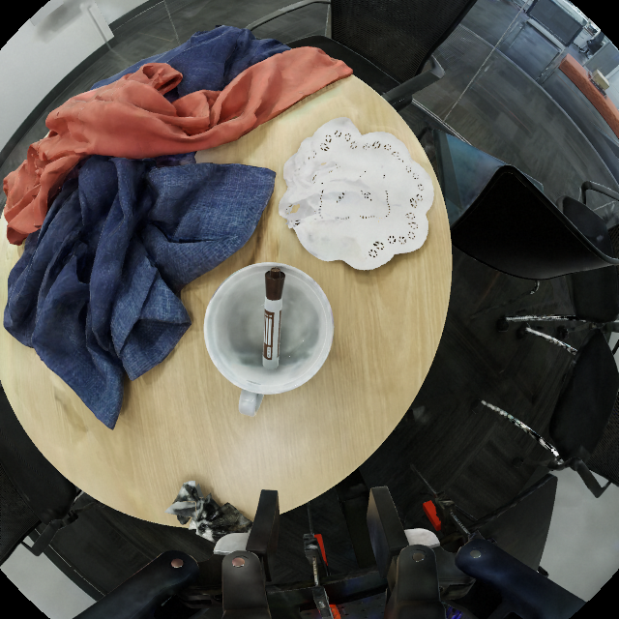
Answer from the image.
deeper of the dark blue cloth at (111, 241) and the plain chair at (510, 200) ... the plain chair
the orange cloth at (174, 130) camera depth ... 28 centimeters
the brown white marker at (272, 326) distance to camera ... 27 centimeters
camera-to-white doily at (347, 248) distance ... 34 centimeters
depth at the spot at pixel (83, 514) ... 91 centimeters
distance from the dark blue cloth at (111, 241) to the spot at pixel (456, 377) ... 124 centimeters
